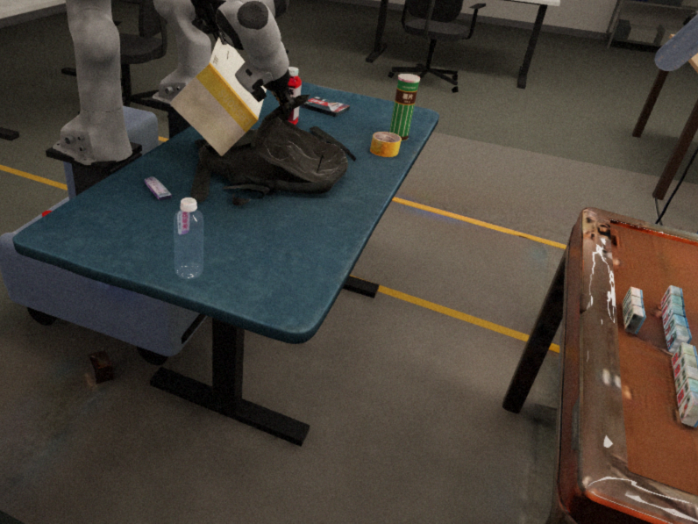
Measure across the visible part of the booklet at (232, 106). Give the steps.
Real span ≈ 20.6 cm
Endpoints: (199, 73), (252, 126)
Span in the image = √((252 − 199)² + (126 − 73)²) = 75 px
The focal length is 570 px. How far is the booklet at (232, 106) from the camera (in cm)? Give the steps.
Distance from the camera = focal length × real span ÷ span in the image = 570 × 20.6 ÷ 75 = 156.6 cm
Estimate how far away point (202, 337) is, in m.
2.161
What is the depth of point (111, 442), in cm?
174.8
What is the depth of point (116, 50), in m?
1.388
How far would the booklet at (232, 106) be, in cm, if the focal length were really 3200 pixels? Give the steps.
Distance from the camera = focal length × real span ÷ span in the image = 3200 × 20.6 ÷ 75 = 878.9 cm
